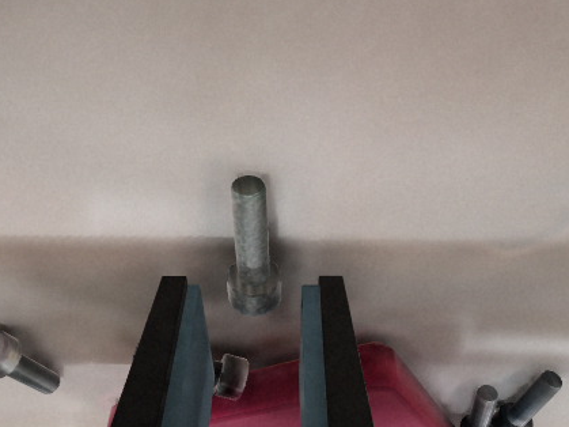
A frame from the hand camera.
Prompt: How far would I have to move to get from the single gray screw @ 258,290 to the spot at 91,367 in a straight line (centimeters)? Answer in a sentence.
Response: The spot at 91,367 lies at a distance from the single gray screw @ 258,290 of about 6.6 centimeters.

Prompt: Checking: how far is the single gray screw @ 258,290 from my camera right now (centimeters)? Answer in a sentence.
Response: The camera is separated from the single gray screw @ 258,290 by 8.9 centimeters.

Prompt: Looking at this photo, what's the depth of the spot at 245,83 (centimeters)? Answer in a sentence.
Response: Measured from the camera, the spot at 245,83 is 6.8 centimeters away.

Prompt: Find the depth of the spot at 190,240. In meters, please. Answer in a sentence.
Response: The z-distance from the camera to the spot at 190,240 is 0.092 meters.

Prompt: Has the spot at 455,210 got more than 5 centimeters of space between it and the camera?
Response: Yes

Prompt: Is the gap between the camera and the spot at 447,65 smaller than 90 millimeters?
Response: Yes

